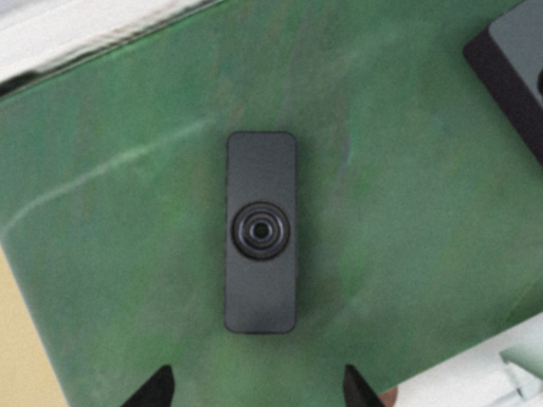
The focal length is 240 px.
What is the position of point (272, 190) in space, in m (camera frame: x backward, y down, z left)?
(-0.148, -0.007, -0.001)

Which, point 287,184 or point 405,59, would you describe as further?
point 405,59

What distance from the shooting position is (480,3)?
179 millimetres

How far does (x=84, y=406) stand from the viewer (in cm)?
16.0

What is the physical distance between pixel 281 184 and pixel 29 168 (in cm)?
17.8

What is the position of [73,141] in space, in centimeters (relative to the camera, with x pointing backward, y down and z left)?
(-17.5, -4.3, 13.9)

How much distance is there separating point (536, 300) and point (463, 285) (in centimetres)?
5.2

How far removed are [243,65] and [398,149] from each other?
12.7cm

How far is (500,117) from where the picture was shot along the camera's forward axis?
0.562ft

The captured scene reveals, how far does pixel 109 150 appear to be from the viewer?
0.571 ft

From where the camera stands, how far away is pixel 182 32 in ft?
0.593

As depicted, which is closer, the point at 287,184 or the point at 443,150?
the point at 287,184

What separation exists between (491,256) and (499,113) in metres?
0.102

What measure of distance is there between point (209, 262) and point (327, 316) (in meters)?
0.090

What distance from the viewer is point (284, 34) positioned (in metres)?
0.179

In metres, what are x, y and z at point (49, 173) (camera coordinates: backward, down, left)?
(-0.173, -0.020, 0.155)

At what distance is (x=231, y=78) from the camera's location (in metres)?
0.177

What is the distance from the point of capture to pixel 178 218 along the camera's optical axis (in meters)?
0.169

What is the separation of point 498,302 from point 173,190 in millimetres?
239

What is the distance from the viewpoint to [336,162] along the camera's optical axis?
171mm
